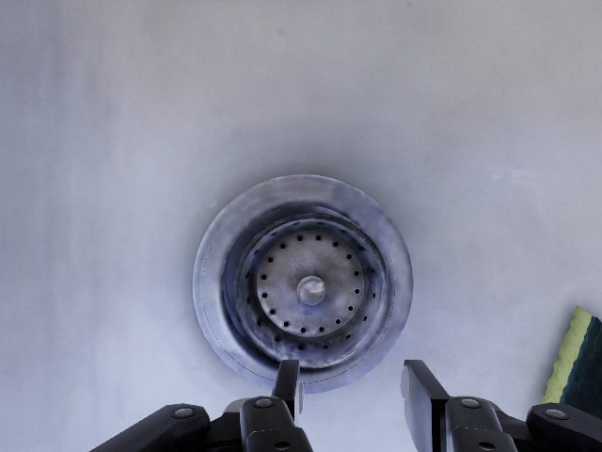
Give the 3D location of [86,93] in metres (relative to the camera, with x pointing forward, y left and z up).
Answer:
(0.211, 0.101, 0.062)

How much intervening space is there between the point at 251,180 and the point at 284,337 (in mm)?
90

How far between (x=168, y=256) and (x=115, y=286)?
0.099 feet

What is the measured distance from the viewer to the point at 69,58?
0.204 meters

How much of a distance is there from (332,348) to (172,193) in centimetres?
11.8

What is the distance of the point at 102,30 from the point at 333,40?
11.0 cm

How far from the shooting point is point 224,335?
231 millimetres

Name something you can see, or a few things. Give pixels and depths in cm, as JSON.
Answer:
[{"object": "sink drain strainer", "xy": [304, 262], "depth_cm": 24.3}]

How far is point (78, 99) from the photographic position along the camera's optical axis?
8.20 inches

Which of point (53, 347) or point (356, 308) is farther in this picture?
point (356, 308)

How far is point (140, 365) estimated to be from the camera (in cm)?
23.1

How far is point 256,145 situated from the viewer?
22.1 cm

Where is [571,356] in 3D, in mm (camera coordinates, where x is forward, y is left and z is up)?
(209, -132, -64)

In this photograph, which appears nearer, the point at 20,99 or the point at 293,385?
the point at 293,385

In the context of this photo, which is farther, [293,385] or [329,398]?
[329,398]

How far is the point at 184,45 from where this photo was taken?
0.216 metres

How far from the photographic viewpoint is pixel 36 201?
192 millimetres

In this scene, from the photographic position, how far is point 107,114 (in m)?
0.218
